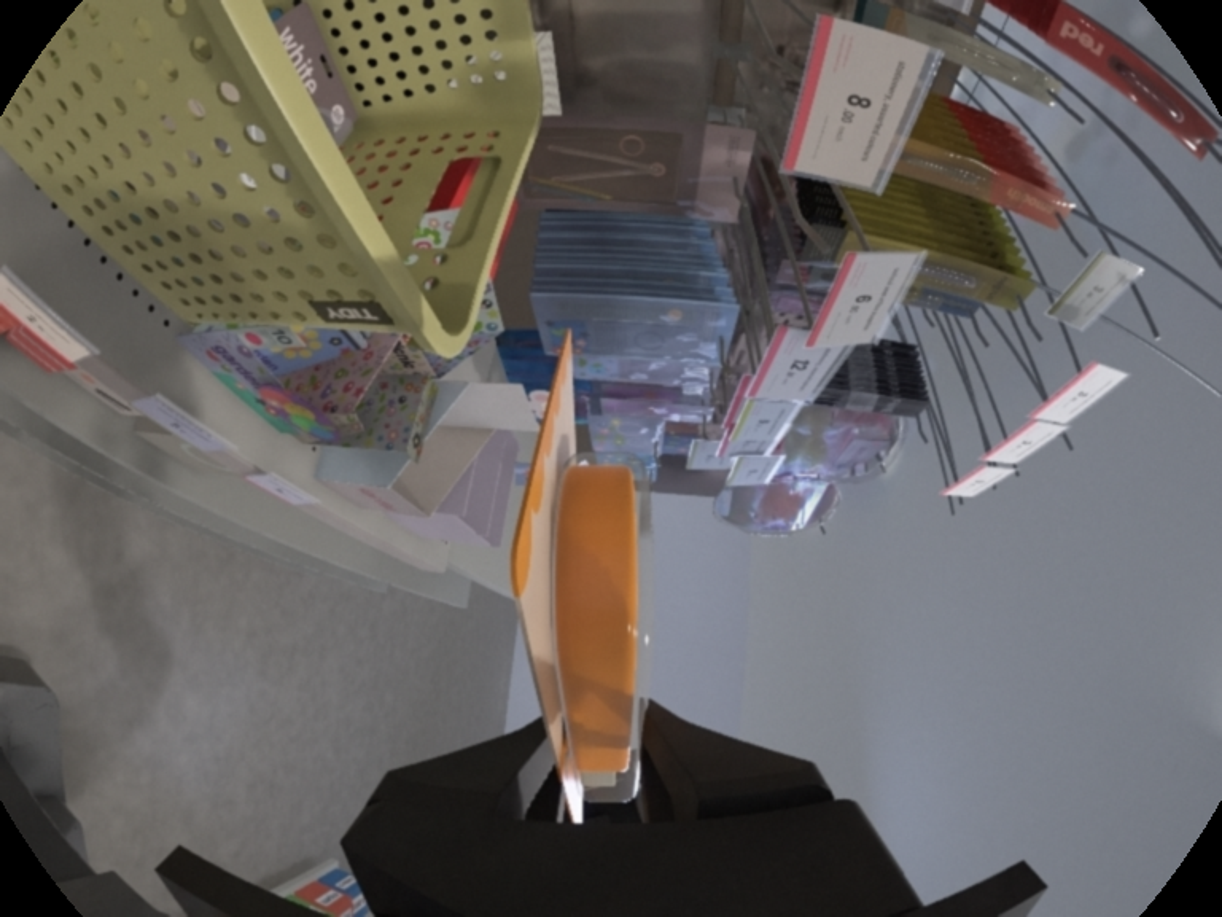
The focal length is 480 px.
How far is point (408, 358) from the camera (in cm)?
38.4
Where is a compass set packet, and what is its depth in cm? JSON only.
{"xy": [630, 155], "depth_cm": 37.4}
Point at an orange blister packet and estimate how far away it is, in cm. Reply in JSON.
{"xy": [595, 661], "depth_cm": 9.1}
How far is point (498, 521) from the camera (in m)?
0.66
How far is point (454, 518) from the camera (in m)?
0.51
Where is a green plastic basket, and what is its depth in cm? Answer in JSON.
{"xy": [342, 276], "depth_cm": 14.6}
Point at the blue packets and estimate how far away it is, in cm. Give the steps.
Location: (629, 331)
Opposite edges: (536, 323), (730, 340)
Apparent size = sqrt((730 - 536)^2 + (340 - 323)^2) = 195 px
True size: about 18.6 cm
Depth = focal length * true size / apparent size = 480 * 18.6 / 195 = 45.8 cm
